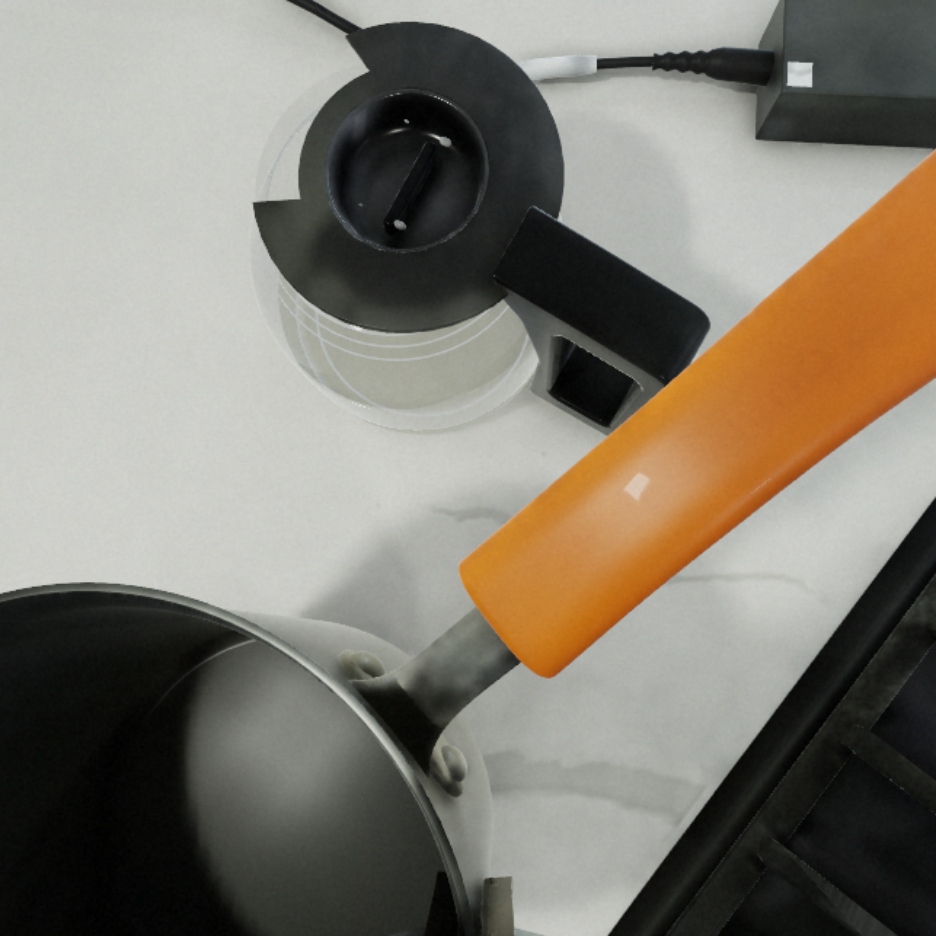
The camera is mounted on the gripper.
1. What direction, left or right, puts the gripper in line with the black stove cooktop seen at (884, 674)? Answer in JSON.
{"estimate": "right"}
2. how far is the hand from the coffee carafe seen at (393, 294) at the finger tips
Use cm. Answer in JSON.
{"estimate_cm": 17.5}
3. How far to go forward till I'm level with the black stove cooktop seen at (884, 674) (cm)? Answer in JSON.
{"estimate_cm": 10.8}
